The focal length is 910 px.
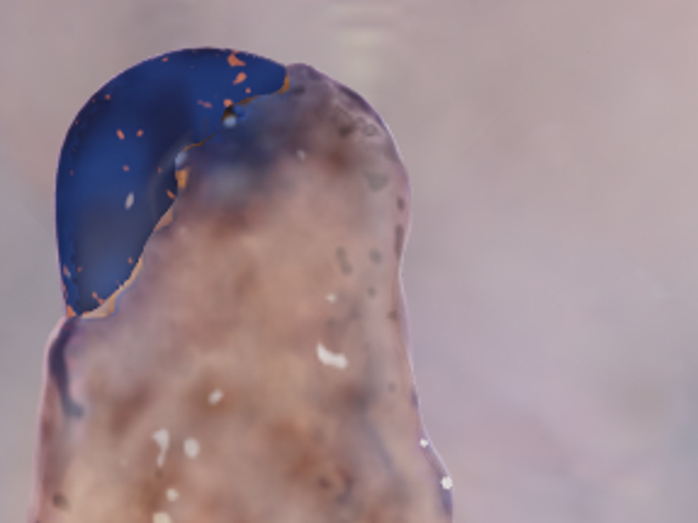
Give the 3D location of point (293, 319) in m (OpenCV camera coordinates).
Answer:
(-0.011, 0.011, 0.169)

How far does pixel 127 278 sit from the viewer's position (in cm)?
16.9

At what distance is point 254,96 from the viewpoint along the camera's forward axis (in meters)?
0.18

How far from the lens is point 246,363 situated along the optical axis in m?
0.17

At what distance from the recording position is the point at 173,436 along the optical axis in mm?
162

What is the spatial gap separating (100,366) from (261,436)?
3.2 cm

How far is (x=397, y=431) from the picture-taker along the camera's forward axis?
17.1 cm

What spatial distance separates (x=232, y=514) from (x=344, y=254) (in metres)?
0.05

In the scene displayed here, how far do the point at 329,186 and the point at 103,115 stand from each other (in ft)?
0.15

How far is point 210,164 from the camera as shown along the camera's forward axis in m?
0.17

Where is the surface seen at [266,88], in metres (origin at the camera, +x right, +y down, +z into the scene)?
(-0.017, -0.034, 0.180)

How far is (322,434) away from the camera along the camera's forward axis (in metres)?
0.17

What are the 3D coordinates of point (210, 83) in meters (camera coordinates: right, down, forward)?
(-0.028, -0.035, 0.178)

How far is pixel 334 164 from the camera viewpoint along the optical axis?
176 millimetres

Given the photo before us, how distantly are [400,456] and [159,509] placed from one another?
45mm

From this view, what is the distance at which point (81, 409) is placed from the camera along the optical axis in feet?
0.53

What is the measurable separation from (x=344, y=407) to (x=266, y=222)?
0.123 feet
